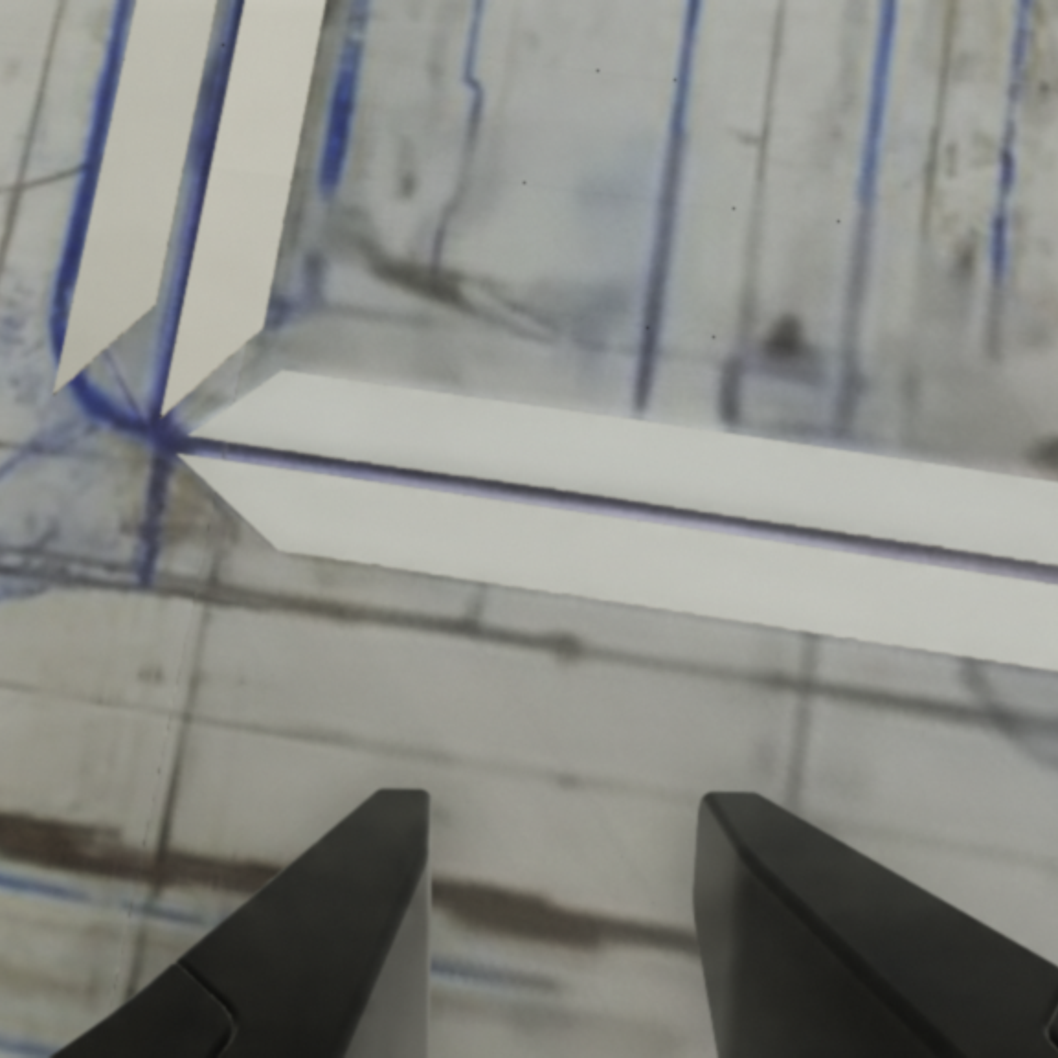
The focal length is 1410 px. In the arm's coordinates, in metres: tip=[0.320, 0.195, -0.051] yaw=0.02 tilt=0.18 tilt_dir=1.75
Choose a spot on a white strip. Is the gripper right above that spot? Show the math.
White strip: at (168, 28)
Spot straight below the gripper: (540, 725)
Offset right in the image ≈ -0.042 m
Offset up in the image ≈ 0.076 m
Image right, in the arm's axes = (cos(yaw), sin(yaw)) = (cos(0.02), sin(0.02)) = (1.000, 0.020)
Image up, in the arm's axes = (-sin(yaw), cos(yaw)) = (-0.020, 1.000)
Move = offset right · image right + offset up · image up = -0.042 · (1.000, 0.020) + 0.076 · (-0.020, 1.000) = (-0.044, 0.075) m
Target = tip + move = (0.320, 0.195) + (-0.044, 0.075) = (0.276, 0.270) m
Length of the move = √((-0.044)² + 0.075²) = 0.087 m
Lined up (within 0.02 m)? 0.087 ≥ 0.02, so no
